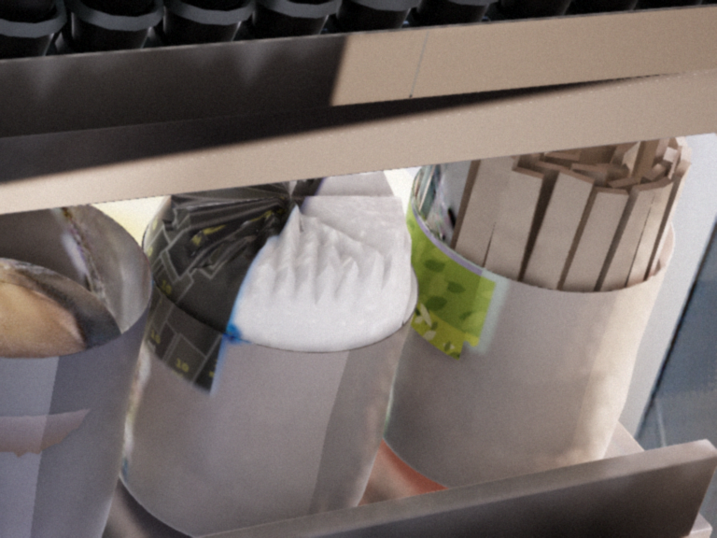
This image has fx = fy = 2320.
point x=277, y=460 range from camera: 1.31 m
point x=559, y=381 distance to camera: 1.39 m
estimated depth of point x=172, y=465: 1.32 m
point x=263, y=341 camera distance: 1.26 m
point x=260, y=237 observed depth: 1.27 m
